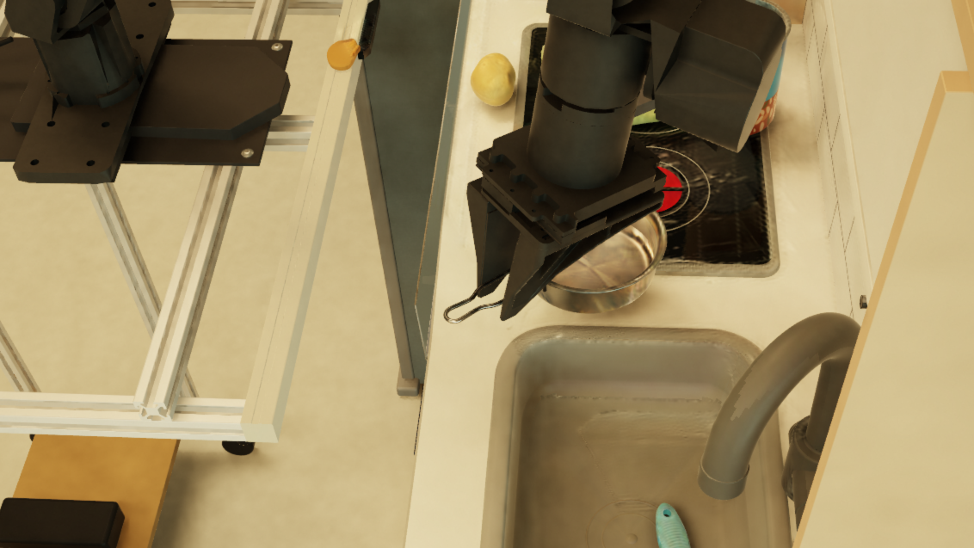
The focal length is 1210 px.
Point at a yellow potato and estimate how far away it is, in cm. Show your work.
Location: (496, 70)
Opposite edges: (477, 96), (511, 63)
Apparent size = √((511 - 477)² + (96 - 63)²) = 47 px
Real size ≈ 3.7 cm
Depth = focal length · real size / apparent size = 1210 · 3.7 / 47 = 95.3 cm
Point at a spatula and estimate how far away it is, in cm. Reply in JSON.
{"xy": [674, 533], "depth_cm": 79.2}
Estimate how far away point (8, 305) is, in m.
1.777
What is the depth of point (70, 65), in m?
0.844
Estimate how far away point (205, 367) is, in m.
1.693
